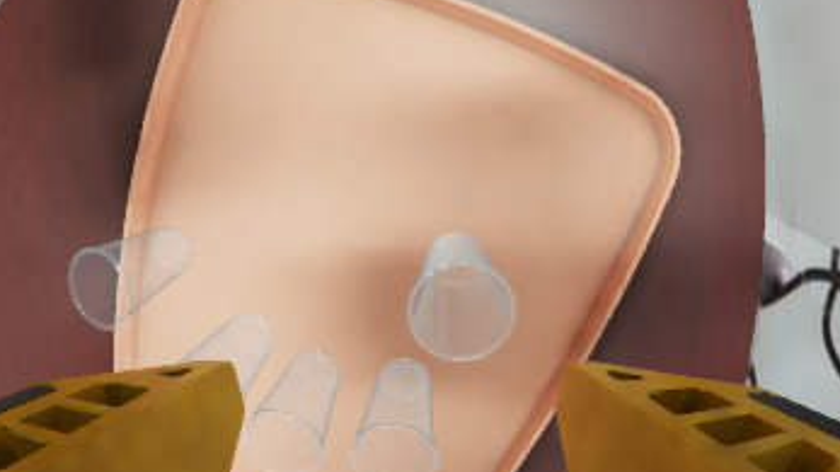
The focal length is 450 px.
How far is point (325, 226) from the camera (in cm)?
18.0
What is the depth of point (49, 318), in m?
0.209
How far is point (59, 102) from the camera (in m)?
0.168
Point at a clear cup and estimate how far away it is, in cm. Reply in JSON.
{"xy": [453, 269], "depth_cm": 18.0}
